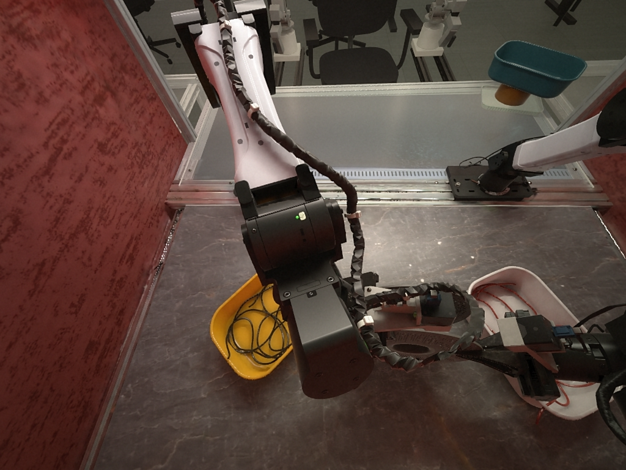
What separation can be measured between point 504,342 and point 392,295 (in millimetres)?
162

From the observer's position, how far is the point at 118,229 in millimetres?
555

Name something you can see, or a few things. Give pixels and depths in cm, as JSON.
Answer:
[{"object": "yellow box", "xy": [238, 361], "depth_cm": 46.3}, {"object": "red cable", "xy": [509, 289], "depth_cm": 52.9}, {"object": "translucent tray", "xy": [532, 104], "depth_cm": 82.6}, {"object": "black cable", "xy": [283, 350], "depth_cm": 45.8}, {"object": "teal tub", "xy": [562, 70], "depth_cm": 78.1}]

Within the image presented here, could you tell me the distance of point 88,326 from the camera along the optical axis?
0.488 meters

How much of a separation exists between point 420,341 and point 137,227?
68.2 centimetres

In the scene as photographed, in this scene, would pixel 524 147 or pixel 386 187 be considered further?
pixel 386 187

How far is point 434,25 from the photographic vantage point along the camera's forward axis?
0.978 meters

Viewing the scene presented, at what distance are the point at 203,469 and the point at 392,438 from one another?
33.7 centimetres

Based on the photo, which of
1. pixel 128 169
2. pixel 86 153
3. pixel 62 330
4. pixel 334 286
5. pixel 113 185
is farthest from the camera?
pixel 128 169

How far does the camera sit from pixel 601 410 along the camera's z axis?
10.44 inches

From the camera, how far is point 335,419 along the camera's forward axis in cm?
44.4

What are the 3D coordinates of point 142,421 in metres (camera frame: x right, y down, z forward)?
(-0.324, 0.355, 0.456)

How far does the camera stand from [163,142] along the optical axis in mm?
709

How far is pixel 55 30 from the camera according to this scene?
16.70 inches

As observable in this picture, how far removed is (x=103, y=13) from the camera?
20.01 inches

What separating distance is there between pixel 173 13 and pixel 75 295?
20.29 inches

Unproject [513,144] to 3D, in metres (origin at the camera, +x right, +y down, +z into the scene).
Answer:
(0.439, -0.198, 0.525)

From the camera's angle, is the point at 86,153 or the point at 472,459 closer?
the point at 472,459
